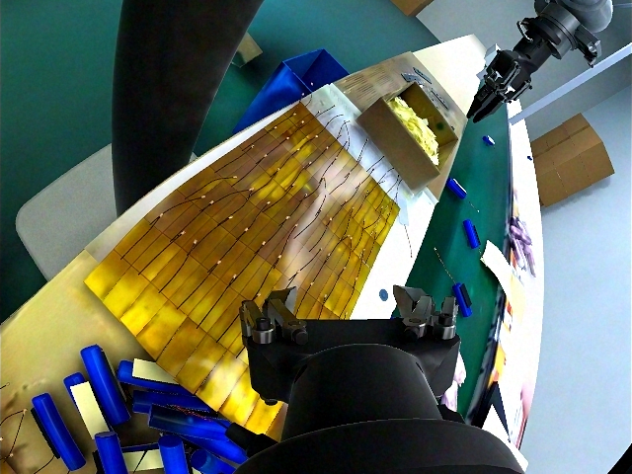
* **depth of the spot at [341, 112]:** 484 millimetres.
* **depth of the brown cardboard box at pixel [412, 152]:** 452 millimetres.
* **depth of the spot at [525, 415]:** 536 millimetres.
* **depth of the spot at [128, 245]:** 236 millimetres.
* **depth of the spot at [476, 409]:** 437 millimetres.
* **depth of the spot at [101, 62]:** 984 millimetres.
